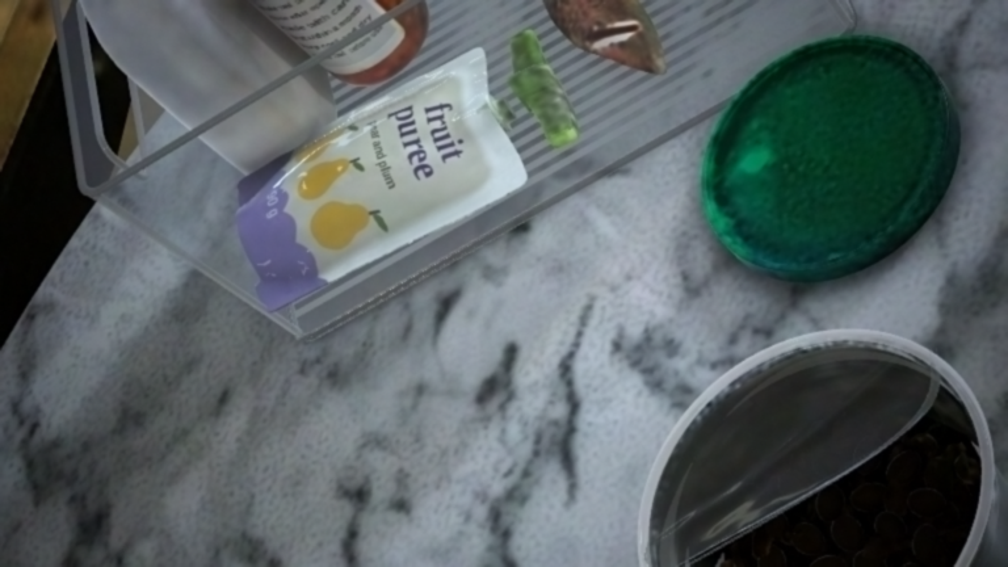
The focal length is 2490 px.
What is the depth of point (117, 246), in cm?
101.8
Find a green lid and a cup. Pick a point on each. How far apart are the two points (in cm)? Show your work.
Green lid: pixel (782, 167), depth ≈ 84.5 cm
Cup: pixel (919, 361), depth ≈ 64.5 cm
Offset across the image ≈ 6.1 cm
Depth offset = 84.5 − 64.5 = 20.0 cm
Total distance = √(offset across the image² + depth offset²) = √(6.1² + 20.0²) = 20.9 cm
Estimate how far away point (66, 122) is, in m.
1.114
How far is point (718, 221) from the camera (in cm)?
84.9
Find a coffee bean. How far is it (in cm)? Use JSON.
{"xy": [929, 540], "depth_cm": 64.4}
